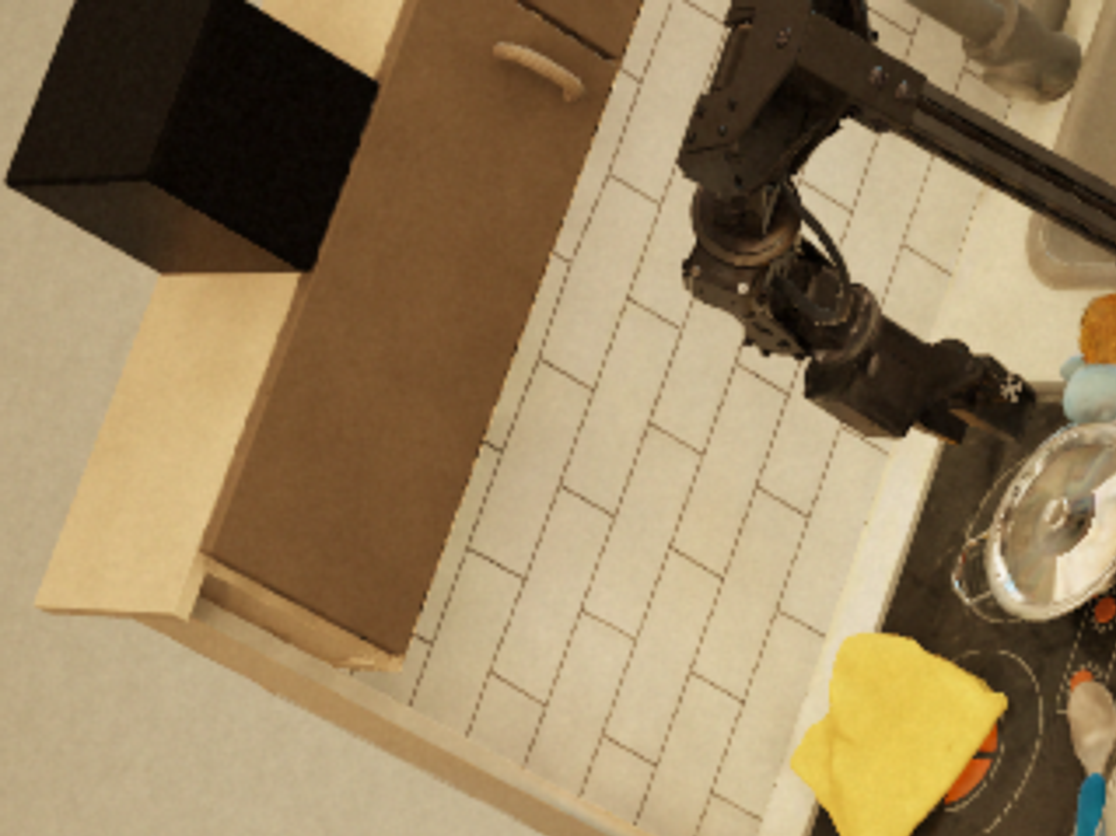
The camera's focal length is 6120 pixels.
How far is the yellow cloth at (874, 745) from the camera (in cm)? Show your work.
Actual size: about 9.1 cm
Edge pixels: (829, 810), (937, 657)
Apparent size = sqrt((937 - 829)^2 + (810 - 657)^2) = 187 px
Depth = focal length * actual size / apparent size = 6120 * 9.1 / 187 = 297.8 cm
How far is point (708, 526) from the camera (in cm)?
298.2
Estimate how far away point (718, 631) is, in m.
2.988
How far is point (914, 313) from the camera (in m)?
3.067
